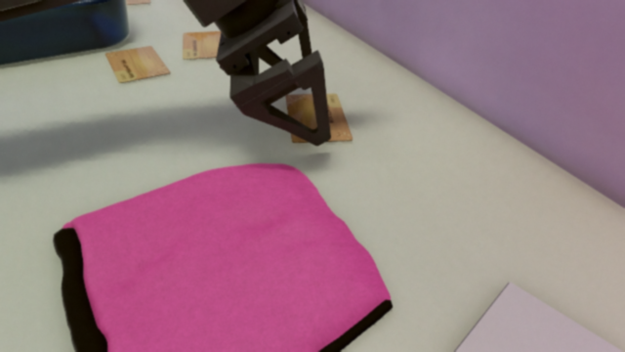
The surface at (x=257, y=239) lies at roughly 9.7 inches from the camera.
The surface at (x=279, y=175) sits 11.8 inches from the camera.
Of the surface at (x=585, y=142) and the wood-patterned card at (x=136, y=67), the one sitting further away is the wood-patterned card at (x=136, y=67).
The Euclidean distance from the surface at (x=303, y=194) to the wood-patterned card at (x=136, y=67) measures 11.1 inches.
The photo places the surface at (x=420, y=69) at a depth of 17.9 inches.
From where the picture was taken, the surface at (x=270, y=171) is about 11.9 inches away.
